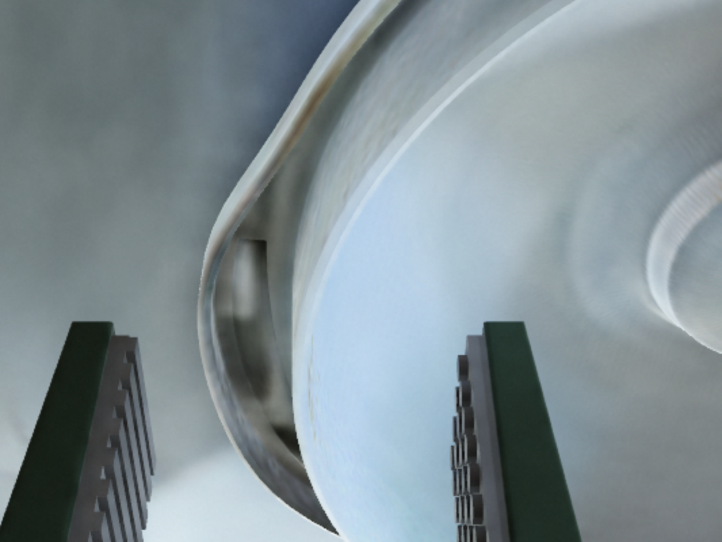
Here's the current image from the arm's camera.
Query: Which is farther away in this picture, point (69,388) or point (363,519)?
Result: Point (363,519)
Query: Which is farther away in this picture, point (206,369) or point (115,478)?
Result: Point (206,369)
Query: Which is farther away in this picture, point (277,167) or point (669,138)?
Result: Point (669,138)
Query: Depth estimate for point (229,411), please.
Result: Approximately 17.0 cm
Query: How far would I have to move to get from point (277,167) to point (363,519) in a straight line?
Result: Approximately 5.7 cm
